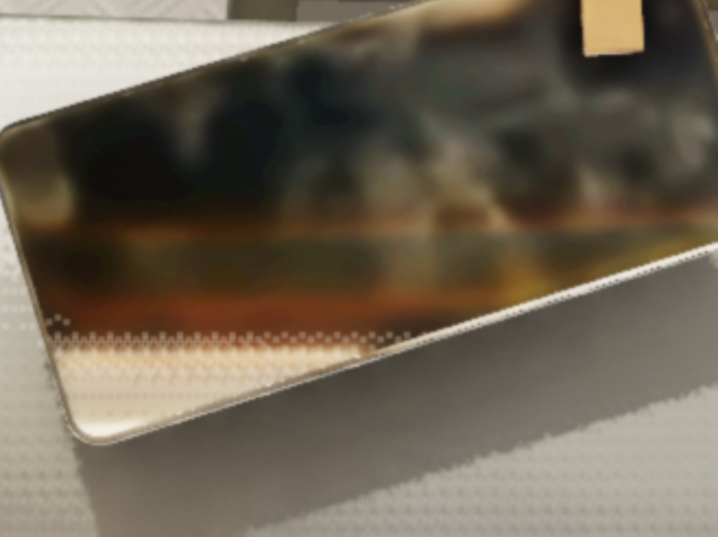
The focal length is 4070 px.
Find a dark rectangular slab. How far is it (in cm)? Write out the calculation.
Location: (326, 234)
Endpoints: (328, 26), (428, 342)
Size in the image = √((428 − 328)² + (342 − 26)²) = 331 px
Real size ≈ 7.5 cm
Distance from the camera = focal length × real size / size in the image = 4070 × 7.5 / 331 = 92.2 cm
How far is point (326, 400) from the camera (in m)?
0.95
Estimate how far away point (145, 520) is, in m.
0.94
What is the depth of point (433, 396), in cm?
95.1
